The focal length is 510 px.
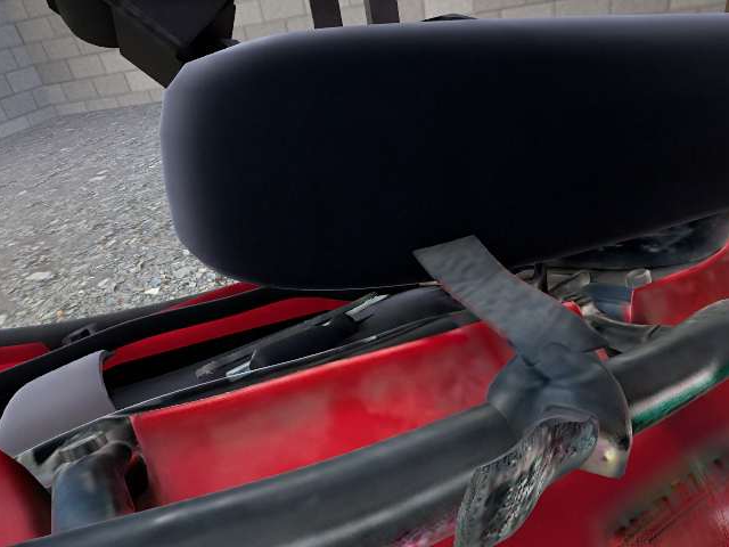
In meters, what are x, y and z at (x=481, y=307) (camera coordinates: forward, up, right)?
(0.145, -0.010, 0.033)

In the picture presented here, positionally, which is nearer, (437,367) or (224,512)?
(224,512)

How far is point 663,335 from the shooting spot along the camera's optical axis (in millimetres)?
165

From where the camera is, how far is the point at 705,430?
19.3 centimetres

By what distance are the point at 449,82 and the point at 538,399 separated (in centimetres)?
10.8

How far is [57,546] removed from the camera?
8.8 cm

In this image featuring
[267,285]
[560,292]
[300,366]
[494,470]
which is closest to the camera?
[494,470]

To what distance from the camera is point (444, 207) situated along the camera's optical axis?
178mm

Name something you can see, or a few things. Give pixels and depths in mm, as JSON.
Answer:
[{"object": "dark grey strap", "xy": [586, 400], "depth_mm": 113}, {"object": "upturned motorcycle seat", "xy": [523, 177], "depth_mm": 183}]

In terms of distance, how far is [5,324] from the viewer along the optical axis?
66.02 inches

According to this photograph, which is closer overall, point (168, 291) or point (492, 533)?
point (492, 533)

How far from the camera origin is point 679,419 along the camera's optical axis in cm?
19.0

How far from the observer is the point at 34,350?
273 millimetres

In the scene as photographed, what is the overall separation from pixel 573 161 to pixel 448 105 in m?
0.05

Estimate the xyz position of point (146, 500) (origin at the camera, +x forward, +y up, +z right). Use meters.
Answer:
(0.139, -0.062, -0.060)

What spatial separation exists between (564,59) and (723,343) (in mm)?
109

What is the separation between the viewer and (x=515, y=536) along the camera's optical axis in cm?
15.1

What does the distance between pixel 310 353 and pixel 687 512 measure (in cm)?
17.4
